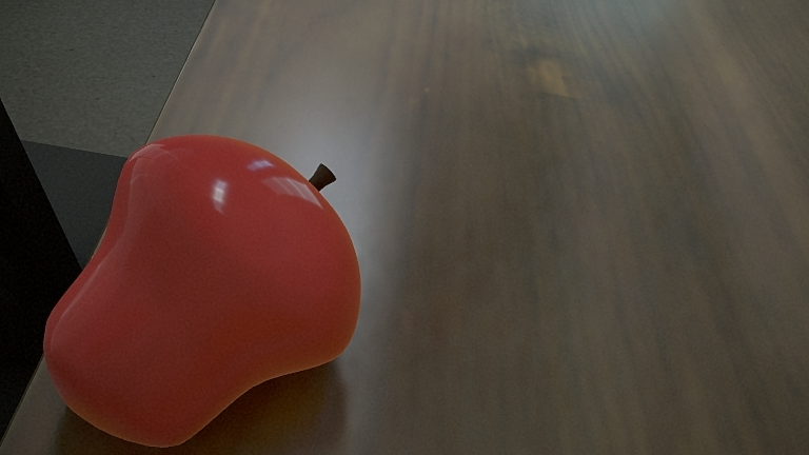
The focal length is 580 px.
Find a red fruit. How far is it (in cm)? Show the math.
Location: (228, 256)
Endpoints: (142, 444), (282, 160)
Apparent size = sqrt((282 - 142)^2 + (444 - 160)^2) = 317 px
Actual size: about 5.7 cm
Distance = focal length * actual size / apparent size = 580 * 5.7 / 317 = 10.4 cm
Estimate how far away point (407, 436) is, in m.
0.135
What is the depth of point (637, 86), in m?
0.239
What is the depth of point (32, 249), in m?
0.704
